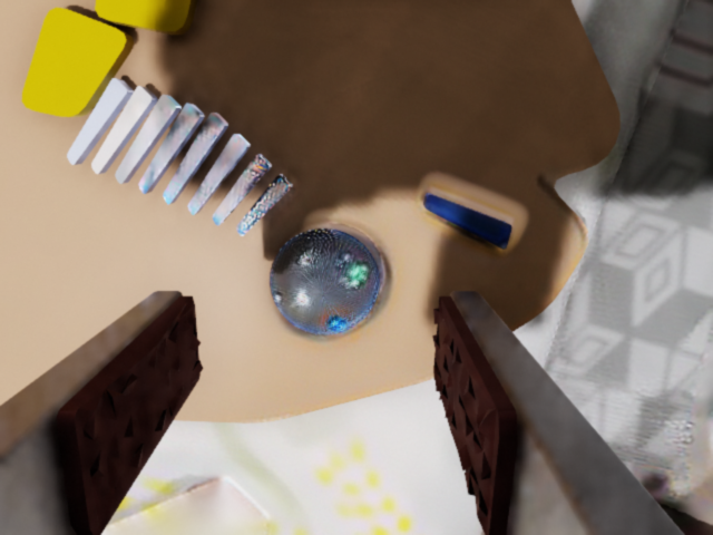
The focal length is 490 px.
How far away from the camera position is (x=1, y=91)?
120 millimetres

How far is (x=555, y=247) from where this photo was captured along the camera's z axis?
130 mm

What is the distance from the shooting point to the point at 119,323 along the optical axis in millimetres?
75

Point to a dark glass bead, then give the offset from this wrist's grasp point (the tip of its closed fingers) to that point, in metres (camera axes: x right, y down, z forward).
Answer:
(316, 270), offset (-0.002, -0.012, 0.027)

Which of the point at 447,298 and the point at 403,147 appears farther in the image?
the point at 403,147

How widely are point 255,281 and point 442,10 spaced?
0.081 metres

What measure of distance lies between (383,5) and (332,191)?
1.76 inches

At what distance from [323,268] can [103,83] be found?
0.068 m

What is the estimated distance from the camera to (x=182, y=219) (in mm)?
128

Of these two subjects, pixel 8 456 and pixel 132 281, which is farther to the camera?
pixel 132 281

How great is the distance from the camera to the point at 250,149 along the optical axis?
0.123 metres

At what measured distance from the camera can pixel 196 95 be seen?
0.120 m

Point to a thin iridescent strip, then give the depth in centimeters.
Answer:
[263, 204], 12.3 centimeters

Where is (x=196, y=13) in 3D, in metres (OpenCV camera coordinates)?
(-0.037, -0.059, 0.115)

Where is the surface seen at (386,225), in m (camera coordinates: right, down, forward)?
(0.008, -0.011, 0.128)

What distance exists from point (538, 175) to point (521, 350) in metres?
0.072

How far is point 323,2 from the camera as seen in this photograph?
0.114 meters

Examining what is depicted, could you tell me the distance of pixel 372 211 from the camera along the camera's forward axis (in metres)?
0.127

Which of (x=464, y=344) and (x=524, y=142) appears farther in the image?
(x=524, y=142)
